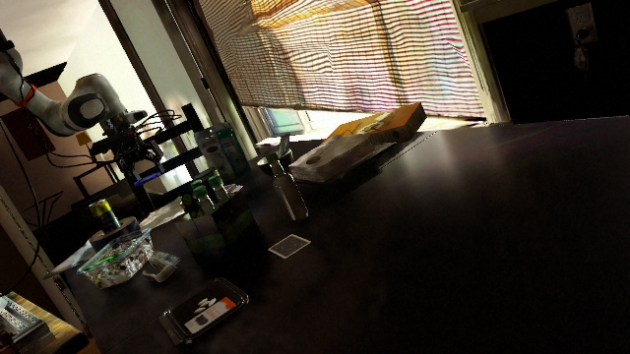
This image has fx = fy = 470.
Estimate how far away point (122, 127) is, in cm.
138.0
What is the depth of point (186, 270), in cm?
105.0
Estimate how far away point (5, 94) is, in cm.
123.8
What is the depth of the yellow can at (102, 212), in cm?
146.5
